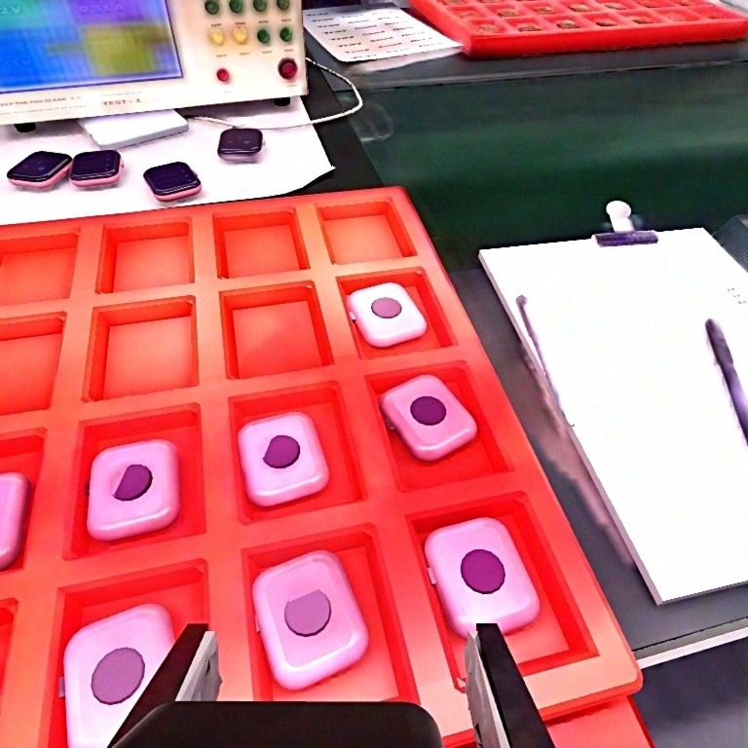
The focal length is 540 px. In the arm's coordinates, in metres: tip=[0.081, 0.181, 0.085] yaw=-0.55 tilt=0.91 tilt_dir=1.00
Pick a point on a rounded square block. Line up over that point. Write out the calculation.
Rounded square block: pixel (140, 504)
Spot straight below the gripper: (348, 732)
Error right in the picture ≈ -0.092 m
Error up in the picture ≈ 0.082 m
Picture right, in the arm's axes = (cos(yaw), sin(yaw)) = (cos(-0.55), sin(-0.55)) = (0.853, -0.523)
Picture up, in the arm's axes = (-sin(yaw), cos(yaw)) = (0.523, 0.853)
Move = error right * picture right + error up * picture up = -0.092 * (0.853, -0.523) + 0.082 * (0.523, 0.853) = (-0.036, 0.118) m
Goal = tip + move = (0.081, 0.181) + (-0.036, 0.118) = (0.045, 0.299) m
Distance to move = sqrt((-0.036)^2 + 0.118^2) = 0.123 m
Lined up before moving (within 0.02 m)? 0.123 >= 0.02, so no
